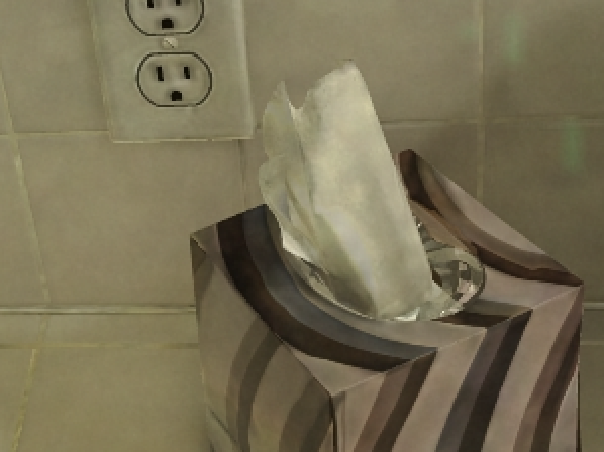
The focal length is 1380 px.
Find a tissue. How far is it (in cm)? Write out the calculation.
Pixel: (316, 180)
Edge pixels: (302, 107), (378, 318)
Apparent span = sqrt((378 - 302)**2 + (318 - 107)**2) = 224 px
True span ~ 8.3 cm
Distance from the camera = focal length * true span / apparent span = 1380 * 8.3 / 224 = 51.1 cm
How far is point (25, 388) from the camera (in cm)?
68.8
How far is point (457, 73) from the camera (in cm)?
62.1
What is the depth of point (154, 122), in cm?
65.2
